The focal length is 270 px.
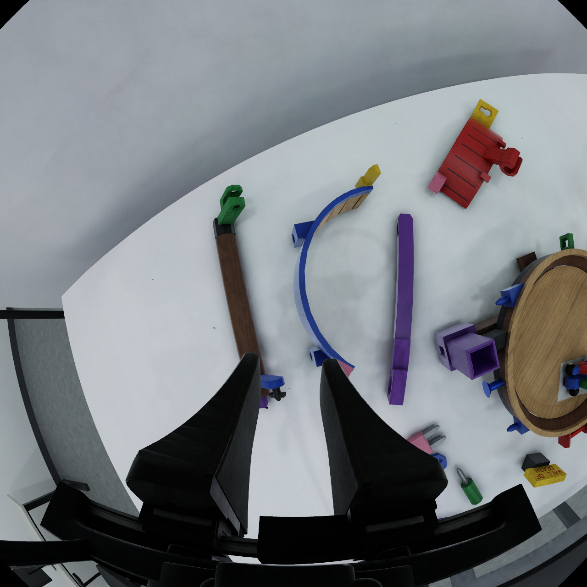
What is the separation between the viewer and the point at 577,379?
0.16 metres

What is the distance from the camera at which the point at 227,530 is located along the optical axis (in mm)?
55

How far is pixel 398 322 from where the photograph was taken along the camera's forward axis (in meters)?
0.26

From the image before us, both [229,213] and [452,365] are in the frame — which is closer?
[452,365]

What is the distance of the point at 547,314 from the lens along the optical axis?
0.624 feet

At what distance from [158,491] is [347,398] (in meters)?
0.07

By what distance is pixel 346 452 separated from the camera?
63 mm

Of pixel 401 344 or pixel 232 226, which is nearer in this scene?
pixel 401 344

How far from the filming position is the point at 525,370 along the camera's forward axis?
194 millimetres

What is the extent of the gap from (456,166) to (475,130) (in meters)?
0.06

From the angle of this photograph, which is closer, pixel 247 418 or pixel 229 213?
pixel 247 418

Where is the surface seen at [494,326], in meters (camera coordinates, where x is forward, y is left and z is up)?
(0.215, -0.196, -0.033)

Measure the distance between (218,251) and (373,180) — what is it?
19.2 centimetres

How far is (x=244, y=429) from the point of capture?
0.266ft

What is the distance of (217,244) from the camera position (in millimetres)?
314

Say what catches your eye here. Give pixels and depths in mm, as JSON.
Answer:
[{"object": "red curved panel", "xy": [475, 136], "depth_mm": 228}, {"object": "sign", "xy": [537, 469], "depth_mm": 183}, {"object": "pink two-pronged block", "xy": [428, 448], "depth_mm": 246}, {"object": "blue panel", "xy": [329, 212], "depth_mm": 240}, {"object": "purple mast", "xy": [405, 269], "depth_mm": 259}, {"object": "long brown bar", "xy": [231, 286], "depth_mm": 302}]

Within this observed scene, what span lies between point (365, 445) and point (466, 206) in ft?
0.97

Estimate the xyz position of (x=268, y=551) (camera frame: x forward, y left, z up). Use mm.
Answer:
(47, 6, -66)
